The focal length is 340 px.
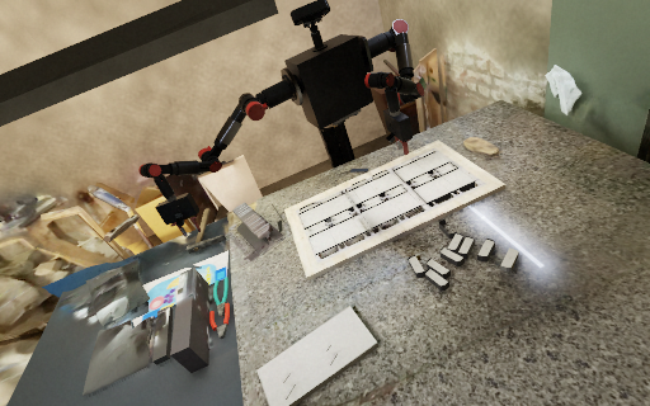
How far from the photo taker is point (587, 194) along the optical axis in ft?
3.340

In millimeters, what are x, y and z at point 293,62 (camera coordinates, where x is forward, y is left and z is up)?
(1433, 129, 584)

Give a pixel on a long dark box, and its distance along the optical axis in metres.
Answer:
[192, 298], 1.079 metres

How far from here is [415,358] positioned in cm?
81.0

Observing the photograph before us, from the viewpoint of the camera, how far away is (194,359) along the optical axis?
972 millimetres

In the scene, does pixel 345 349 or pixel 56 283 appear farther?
pixel 56 283

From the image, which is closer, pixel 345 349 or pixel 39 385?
pixel 345 349

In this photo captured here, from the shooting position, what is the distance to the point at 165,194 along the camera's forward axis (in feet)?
4.462

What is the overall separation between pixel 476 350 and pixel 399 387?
0.194 m

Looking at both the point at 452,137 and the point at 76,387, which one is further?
the point at 452,137

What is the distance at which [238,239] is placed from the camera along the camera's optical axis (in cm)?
139.5

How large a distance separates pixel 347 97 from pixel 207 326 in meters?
1.087

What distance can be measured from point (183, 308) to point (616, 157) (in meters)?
1.437

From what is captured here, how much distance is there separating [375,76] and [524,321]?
0.901 metres

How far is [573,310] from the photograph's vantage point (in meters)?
0.783

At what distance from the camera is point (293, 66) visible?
4.706 feet

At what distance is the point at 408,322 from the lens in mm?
885

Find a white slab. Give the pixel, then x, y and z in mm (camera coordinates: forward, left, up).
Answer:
(343,335), at (894, -48, -344)

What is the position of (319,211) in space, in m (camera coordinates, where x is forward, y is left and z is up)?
(1.337, 0.022, -0.032)
